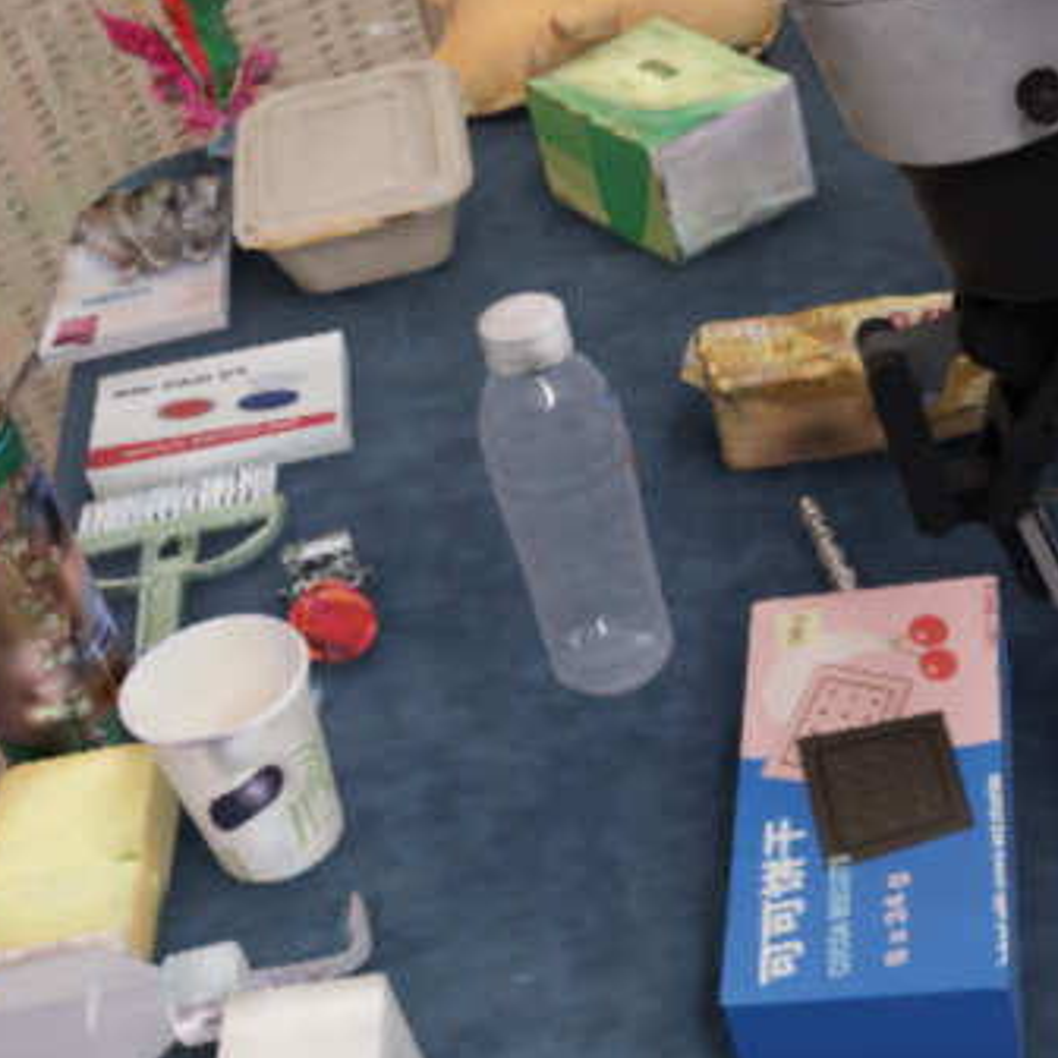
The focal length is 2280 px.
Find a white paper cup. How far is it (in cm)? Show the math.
Pixel: (250, 754)
Opposite edges: (179, 630), (330, 849)
Apparent size = √((330 − 179)² + (849 − 630)²) = 266 px
Physical size ≈ 10.5 cm
Distance = focal length × physical size ÷ apparent size = 2280 × 10.5 ÷ 266 = 90.0 cm
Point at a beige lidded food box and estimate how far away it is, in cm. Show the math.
Pixel: (360, 262)
Opposite edges: (293, 277), (456, 223)
Apparent size = √((456 − 293)² + (277 − 223)²) = 172 px
Physical size ≈ 9.5 cm
Distance = focal length × physical size ÷ apparent size = 2280 × 9.5 ÷ 172 = 125.9 cm
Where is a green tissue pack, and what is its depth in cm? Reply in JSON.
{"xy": [716, 168], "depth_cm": 118.7}
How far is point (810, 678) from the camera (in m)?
0.856
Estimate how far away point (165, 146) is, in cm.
163.3
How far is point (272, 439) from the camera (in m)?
1.125
